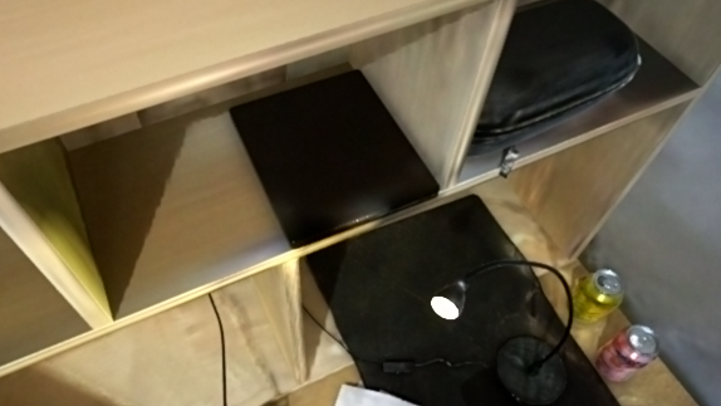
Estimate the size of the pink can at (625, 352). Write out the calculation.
Actual size ~ 12.3 cm
Edge pixels: (599, 372), (654, 332)
Size in pixels = sqrt((654 - 599)**2 + (372 - 332)**2) = 68 px
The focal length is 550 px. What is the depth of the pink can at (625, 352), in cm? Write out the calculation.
Distance = focal length * actual size / size in pixels = 550 * 12.3 / 68 = 99.5 cm
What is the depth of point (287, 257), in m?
0.59
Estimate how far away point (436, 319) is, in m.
1.04
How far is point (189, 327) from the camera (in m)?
1.03
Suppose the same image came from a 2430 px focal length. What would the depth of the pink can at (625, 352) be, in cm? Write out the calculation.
Distance = focal length * actual size / size in pixels = 2430 * 12.3 / 68 = 439.5 cm
